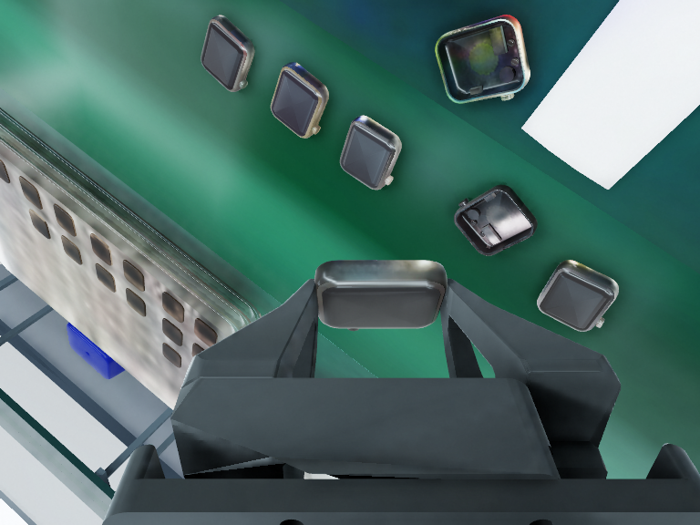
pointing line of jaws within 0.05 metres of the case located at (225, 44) No
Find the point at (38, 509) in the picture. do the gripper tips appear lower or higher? Higher
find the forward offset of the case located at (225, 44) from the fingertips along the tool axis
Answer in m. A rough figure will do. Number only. 0.23
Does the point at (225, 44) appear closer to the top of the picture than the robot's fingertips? Yes
